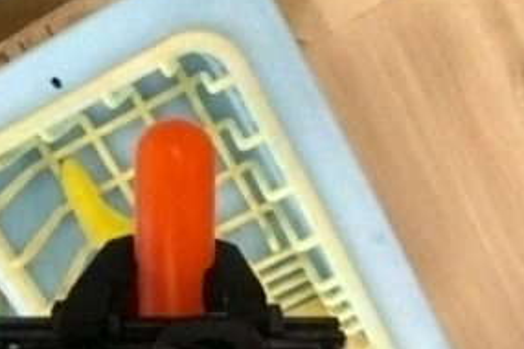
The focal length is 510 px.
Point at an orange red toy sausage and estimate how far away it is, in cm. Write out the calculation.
Location: (182, 153)
Edges: (134, 216), (215, 216)
Span in pixels = 215 - 134 = 81 px
Physical span ≈ 2.5 cm
Distance from the camera = focal length · physical span / span in pixels = 510 · 2.5 / 81 = 15.7 cm
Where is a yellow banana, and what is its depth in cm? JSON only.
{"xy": [109, 225], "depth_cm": 23.3}
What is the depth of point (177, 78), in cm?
25.2
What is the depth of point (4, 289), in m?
0.217
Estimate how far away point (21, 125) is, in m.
0.194
